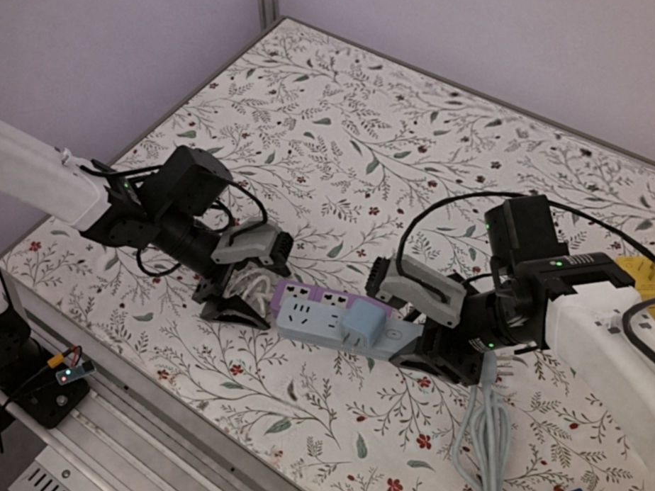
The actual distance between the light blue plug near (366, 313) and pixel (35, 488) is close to 43.0 centimeters.
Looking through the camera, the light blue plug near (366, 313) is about 67.5 centimeters away.
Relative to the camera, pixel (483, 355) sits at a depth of 64.2 centimeters.
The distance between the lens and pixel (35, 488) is 71.7 centimeters.
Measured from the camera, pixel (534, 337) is 50.0 centimeters away.
